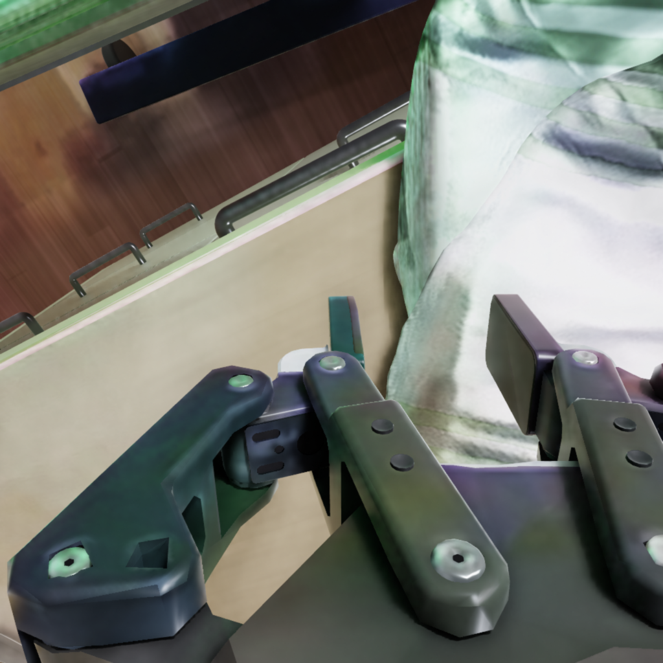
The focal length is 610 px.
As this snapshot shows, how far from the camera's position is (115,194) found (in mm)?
1171

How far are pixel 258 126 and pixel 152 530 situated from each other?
3.535ft

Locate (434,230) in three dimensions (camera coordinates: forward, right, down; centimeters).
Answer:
(17.6, 3.0, -2.9)

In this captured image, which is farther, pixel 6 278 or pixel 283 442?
pixel 6 278

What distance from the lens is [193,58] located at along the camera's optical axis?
941mm

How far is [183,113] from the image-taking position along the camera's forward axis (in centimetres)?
108.8

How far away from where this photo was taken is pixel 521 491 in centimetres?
9.2

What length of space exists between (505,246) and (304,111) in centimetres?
95.7

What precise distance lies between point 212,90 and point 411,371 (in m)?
0.999

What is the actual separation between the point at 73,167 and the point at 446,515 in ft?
4.081

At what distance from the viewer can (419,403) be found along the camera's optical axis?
0.200 metres

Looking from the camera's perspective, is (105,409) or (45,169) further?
(45,169)

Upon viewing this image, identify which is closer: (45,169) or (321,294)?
(321,294)

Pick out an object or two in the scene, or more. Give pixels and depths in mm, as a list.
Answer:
- dark grey bar handle (377, 136): 277 mm

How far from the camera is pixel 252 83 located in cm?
104.9

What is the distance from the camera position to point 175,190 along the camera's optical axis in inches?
45.28

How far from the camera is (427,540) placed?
72 mm

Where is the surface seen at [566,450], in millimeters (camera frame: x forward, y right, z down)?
(104, 41, 21)
